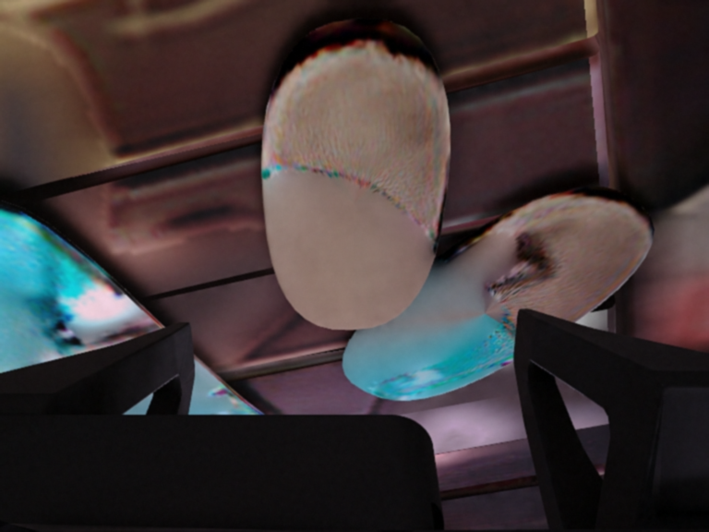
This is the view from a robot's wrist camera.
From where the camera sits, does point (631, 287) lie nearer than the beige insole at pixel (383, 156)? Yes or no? no
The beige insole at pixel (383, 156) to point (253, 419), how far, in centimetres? 14.9 cm
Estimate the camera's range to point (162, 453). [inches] 4.0 in
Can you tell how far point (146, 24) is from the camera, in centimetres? 21.9 cm
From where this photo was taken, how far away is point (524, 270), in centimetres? 27.6 cm
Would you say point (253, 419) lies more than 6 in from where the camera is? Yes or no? no
